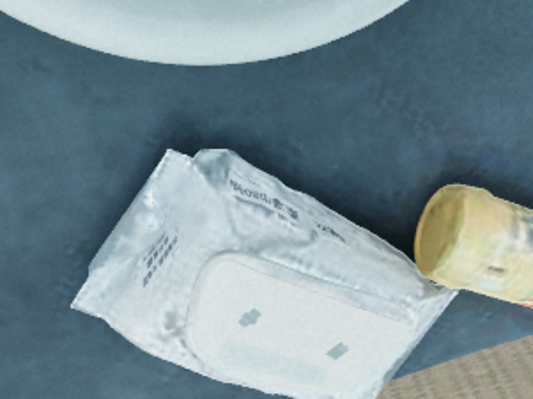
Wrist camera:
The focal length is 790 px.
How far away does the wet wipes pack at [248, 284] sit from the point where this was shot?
Somewhere near 38.8 cm.
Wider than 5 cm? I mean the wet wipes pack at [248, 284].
Yes.
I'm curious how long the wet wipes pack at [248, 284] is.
Somewhere around 17.1 cm.
